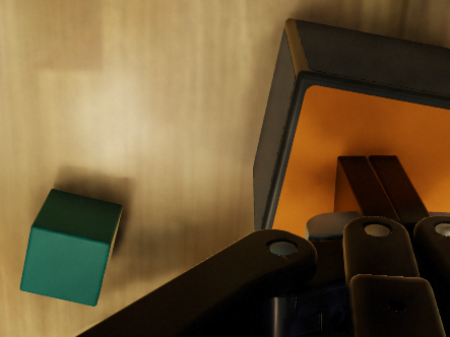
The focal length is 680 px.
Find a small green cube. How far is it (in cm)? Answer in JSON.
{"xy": [84, 256], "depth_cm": 21.4}
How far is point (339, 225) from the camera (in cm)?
14.0
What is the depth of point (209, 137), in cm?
22.7
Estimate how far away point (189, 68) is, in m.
0.218
